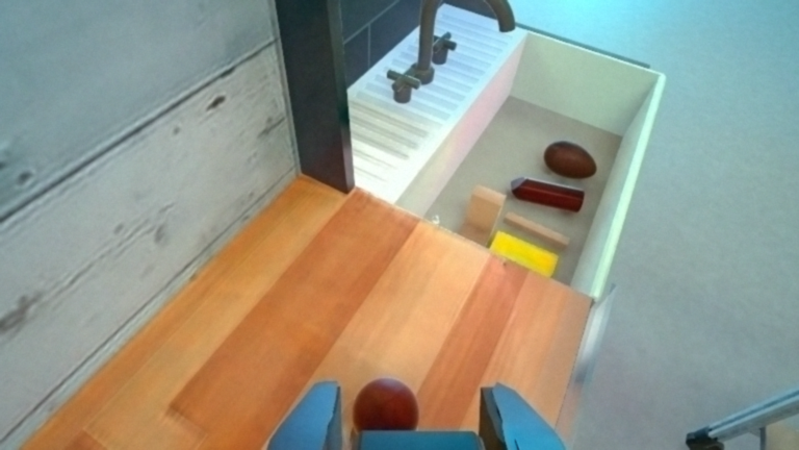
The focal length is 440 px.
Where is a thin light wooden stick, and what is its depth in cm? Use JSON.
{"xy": [557, 241], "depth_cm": 45.0}
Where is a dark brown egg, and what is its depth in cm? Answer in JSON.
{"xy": [568, 165], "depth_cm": 49.3}
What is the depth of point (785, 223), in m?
1.120
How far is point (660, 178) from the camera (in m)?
1.192
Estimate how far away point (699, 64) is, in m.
1.580
